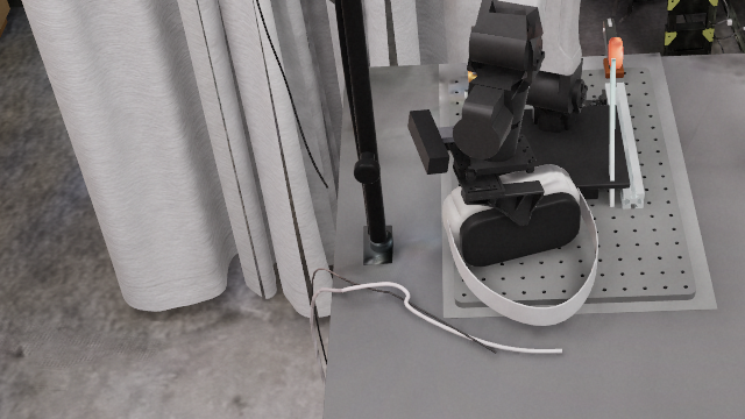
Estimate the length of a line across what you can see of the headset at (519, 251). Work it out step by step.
Physical span: about 18.9 cm
Edges: (457, 268), (597, 231)
Apparent span = sqrt((597 - 457)^2 + (268 - 231)^2) = 145 px
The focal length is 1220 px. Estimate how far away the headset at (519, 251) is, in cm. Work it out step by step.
Depth = focal length * physical span / apparent span = 1220 * 18.9 / 145 = 159.0 cm
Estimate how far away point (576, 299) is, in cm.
150.5
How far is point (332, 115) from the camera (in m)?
2.814
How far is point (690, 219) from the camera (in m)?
1.637
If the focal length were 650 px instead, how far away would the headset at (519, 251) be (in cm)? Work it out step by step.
Depth = focal length * physical span / apparent span = 650 * 18.9 / 145 = 84.7 cm
